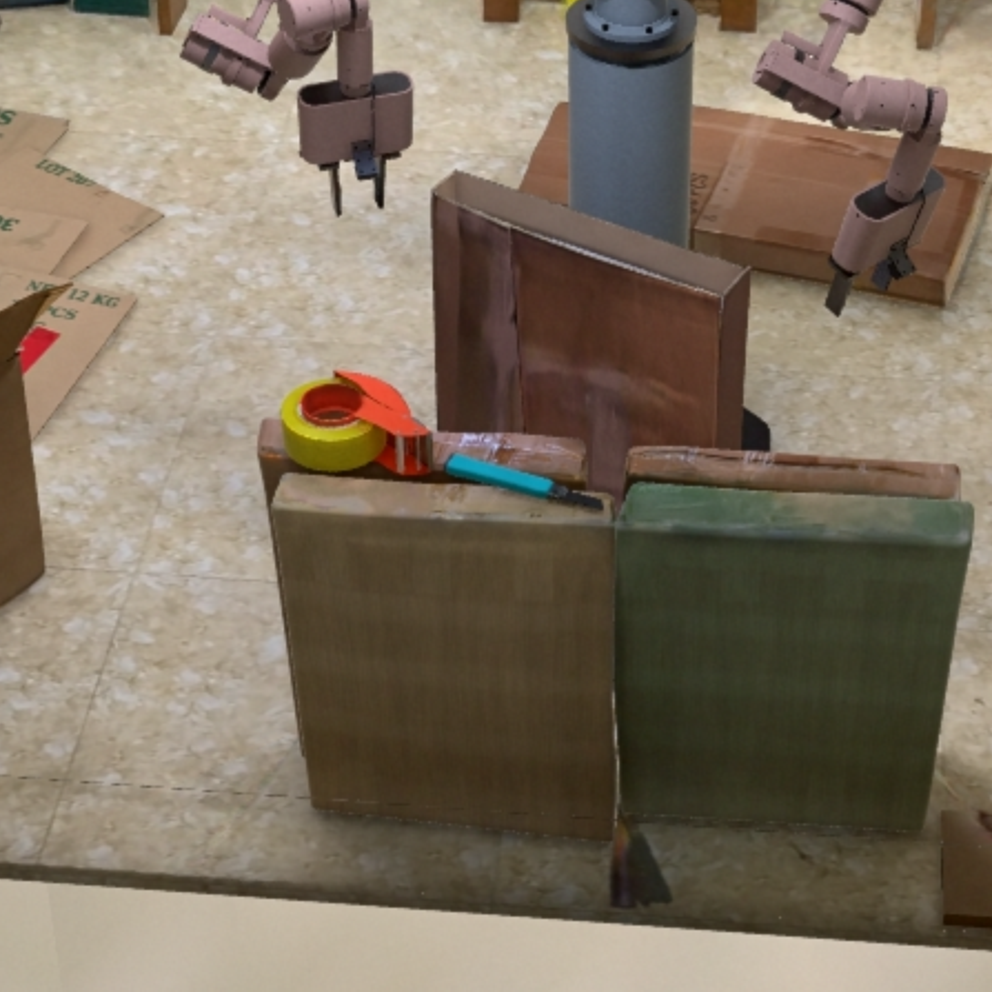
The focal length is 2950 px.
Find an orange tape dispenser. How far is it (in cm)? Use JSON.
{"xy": [385, 424], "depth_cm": 359.1}
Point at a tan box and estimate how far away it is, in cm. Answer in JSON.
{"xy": [440, 671], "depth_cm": 374.1}
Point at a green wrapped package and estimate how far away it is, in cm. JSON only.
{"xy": [760, 680], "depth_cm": 374.0}
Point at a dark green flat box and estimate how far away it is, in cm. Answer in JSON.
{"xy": [129, 5], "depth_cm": 577.4}
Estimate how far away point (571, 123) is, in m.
4.19
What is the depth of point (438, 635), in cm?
368.5
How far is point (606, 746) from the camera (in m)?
3.83
